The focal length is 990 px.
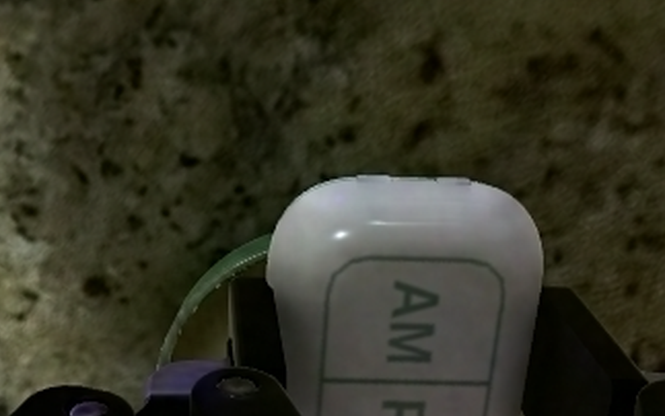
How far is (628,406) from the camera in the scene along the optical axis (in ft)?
0.45

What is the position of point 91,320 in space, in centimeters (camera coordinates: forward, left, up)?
(22.4, 5.6, -2.6)

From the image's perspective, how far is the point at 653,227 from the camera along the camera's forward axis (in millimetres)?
234

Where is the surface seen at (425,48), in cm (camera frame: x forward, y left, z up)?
(21.4, -1.9, 3.3)

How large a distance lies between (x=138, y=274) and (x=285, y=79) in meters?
0.06

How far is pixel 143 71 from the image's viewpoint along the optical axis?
208 mm

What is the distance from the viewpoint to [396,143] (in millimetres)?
220

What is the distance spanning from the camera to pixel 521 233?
0.512 feet

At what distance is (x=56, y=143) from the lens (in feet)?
0.69

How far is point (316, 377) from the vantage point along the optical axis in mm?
156

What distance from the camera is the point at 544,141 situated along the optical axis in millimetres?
224

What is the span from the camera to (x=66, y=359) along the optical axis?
226 mm

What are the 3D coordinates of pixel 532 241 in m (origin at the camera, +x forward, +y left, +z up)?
(0.157, -0.031, -0.006)
